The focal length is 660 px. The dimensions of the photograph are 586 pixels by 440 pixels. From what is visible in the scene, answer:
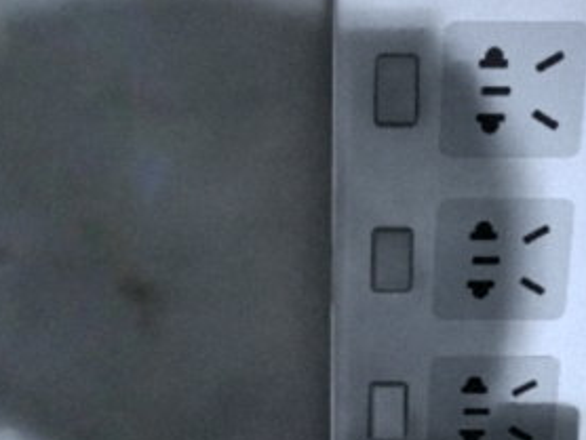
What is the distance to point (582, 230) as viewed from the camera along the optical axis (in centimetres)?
16.5

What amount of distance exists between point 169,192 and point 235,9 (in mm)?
55

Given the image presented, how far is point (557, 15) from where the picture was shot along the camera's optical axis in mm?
158

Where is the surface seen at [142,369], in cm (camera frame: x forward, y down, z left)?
(20.7, 4.8, 4.8)

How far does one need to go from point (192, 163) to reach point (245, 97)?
0.97 inches

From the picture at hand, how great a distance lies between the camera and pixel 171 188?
19.9 cm

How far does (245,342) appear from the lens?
0.205 m

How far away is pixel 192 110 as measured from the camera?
19.6 centimetres

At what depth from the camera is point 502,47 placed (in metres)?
0.160

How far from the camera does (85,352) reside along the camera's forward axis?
207mm

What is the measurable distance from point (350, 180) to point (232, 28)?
0.060m

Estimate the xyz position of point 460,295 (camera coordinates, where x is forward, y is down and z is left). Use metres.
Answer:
(0.168, 0.020, -0.044)

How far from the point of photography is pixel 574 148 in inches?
6.37

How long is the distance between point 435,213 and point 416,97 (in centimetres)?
2.9

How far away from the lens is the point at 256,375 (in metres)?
0.206

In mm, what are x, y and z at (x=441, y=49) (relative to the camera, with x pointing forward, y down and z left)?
(161, -41, -36)

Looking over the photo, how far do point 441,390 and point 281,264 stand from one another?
0.202 ft
